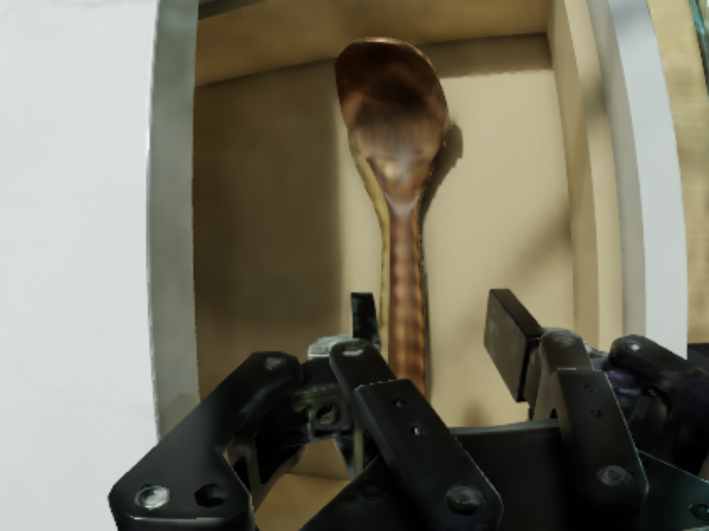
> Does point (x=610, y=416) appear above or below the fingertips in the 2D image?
below
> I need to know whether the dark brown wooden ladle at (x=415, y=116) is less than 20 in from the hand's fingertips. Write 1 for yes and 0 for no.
1
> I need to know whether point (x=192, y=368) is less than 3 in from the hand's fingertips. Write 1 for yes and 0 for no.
0
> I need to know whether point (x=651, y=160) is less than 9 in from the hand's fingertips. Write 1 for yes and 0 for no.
1
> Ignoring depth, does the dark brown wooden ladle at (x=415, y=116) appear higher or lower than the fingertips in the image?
higher
